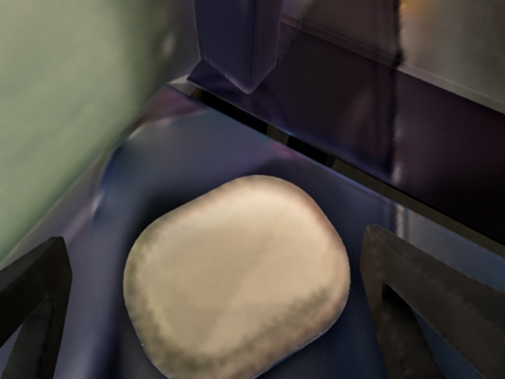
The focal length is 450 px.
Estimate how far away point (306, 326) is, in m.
0.110
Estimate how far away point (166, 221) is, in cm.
12.3
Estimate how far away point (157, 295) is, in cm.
11.1
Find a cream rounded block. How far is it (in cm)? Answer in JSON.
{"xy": [233, 256], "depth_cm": 11.6}
